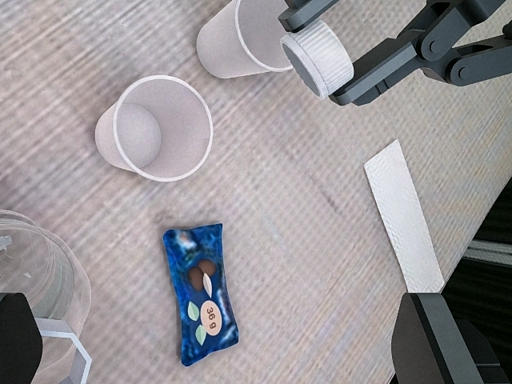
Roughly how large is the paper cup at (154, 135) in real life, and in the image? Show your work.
Actual span ≈ 7.0 cm
Edge pixels: (125, 169), (196, 90)
Span in pixels = √((196 − 125)² + (169 − 90)²) = 106 px
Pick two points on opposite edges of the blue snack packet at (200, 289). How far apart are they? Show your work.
Actual span ≈ 11.0 cm
Edge pixels: (192, 228), (210, 352)
Span in pixels = √((210 − 192)² + (352 − 228)²) = 125 px
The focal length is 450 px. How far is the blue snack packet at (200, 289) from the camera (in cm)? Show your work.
Distance from the camera = focal length × actual span / span in pixels = 450 × 11.0 / 125 = 39.6 cm
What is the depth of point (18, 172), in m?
0.317
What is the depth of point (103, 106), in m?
0.347
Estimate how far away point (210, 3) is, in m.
0.394
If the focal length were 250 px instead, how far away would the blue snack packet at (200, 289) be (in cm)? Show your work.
Distance from the camera = focal length × actual span / span in pixels = 250 × 11.0 / 125 = 22.0 cm
